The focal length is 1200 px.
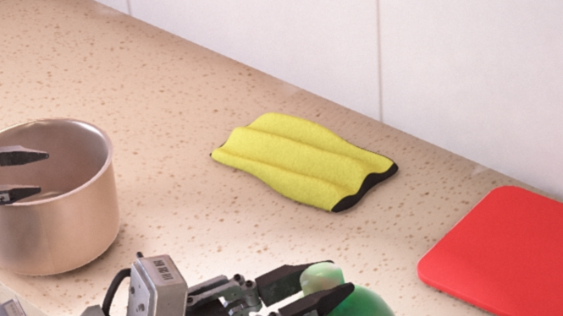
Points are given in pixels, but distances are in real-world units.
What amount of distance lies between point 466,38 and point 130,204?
54.0cm

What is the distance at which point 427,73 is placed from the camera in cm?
176.9

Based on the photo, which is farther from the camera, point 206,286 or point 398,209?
point 398,209

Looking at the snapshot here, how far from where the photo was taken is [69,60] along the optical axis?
2.120m

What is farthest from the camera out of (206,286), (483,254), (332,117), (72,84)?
(72,84)

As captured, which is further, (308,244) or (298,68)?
(298,68)

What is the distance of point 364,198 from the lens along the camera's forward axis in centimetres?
173.1

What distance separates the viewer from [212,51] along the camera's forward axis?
211.1cm

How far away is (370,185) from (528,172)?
0.746 ft

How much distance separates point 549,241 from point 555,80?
0.706 feet

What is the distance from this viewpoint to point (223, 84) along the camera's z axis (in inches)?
79.40

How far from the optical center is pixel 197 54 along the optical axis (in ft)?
6.912

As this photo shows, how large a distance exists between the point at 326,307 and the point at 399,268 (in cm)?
74.0

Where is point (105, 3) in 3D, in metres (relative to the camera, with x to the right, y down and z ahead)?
(-0.334, -0.293, 2.284)

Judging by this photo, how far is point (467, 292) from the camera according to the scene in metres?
1.528

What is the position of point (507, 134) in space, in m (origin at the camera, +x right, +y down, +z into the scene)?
(0.323, -0.033, 1.715)

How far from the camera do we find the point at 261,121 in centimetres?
188.5
